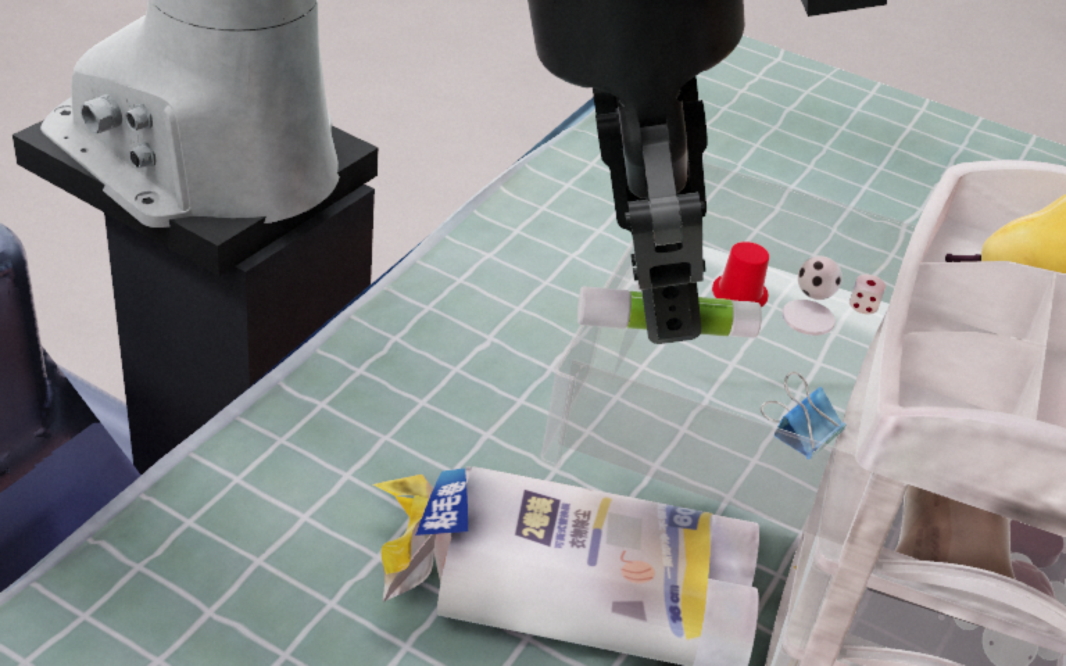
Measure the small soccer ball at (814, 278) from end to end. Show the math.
Real size ≈ 2.4 cm
Opposite edges: (796, 278), (842, 278)
Size in pixels = 842 − 796 = 46 px
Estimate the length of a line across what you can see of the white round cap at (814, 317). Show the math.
Real size ≈ 2.9 cm
Opposite edges: (782, 317), (834, 317)
Size in pixels = 834 − 782 = 52 px
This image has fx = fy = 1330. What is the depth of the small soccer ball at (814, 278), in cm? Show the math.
Distance from the camera = focal length × real size ÷ size in pixels = 1330 × 2.4 ÷ 46 = 69.4 cm
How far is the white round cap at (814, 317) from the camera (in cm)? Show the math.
Distance from the camera = focal length × real size ÷ size in pixels = 1330 × 2.9 ÷ 52 = 74.2 cm
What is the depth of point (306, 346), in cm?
86.2
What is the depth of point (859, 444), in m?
0.56
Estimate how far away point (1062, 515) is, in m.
0.53
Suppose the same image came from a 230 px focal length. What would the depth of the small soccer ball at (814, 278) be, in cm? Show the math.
Distance from the camera = focal length × real size ÷ size in pixels = 230 × 2.4 ÷ 46 = 12.0 cm
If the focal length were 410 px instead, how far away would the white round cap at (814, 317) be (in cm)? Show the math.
Distance from the camera = focal length × real size ÷ size in pixels = 410 × 2.9 ÷ 52 = 22.9 cm
